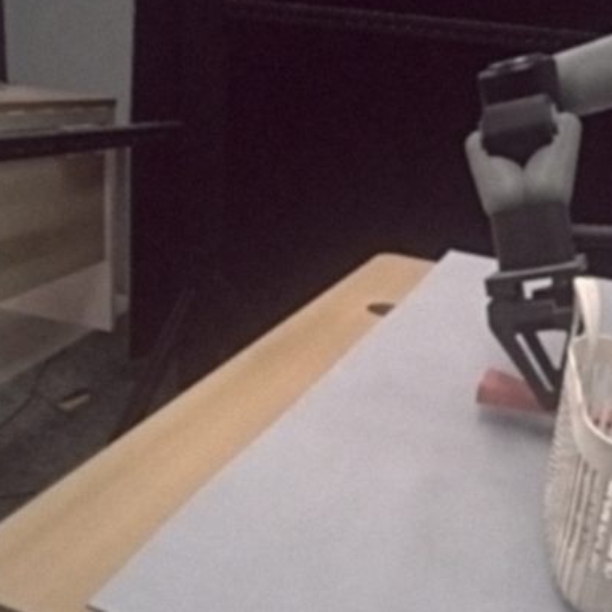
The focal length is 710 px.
| farthest of the point at (609, 140) and the point at (483, 272) | the point at (609, 140) |
| depth of the point at (181, 312) | 183cm |
| the point at (236, 463) camera distance | 47cm |
| depth at the point at (454, 192) | 185cm |
